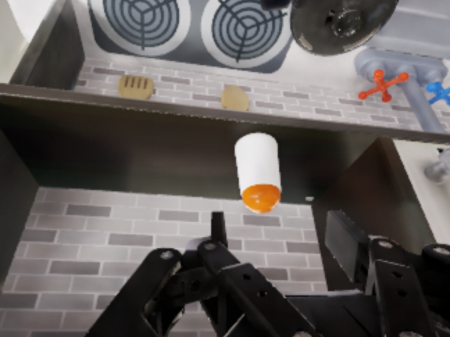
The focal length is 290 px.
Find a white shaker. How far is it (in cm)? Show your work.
Location: (256, 149)
Endpoints: (254, 133), (261, 213)
Size in the image = √((261 - 254)² + (213 - 133)²) = 80 px
Real size ≈ 6.1 cm
Distance from the camera = focal length · real size / size in the image = 290 · 6.1 / 80 = 22.1 cm
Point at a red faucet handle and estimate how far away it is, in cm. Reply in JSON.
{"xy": [381, 85], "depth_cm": 37.1}
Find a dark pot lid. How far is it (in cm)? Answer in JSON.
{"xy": [356, 4], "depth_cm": 32.1}
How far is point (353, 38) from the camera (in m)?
0.35
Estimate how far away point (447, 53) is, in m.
0.40
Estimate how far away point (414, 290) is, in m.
0.08
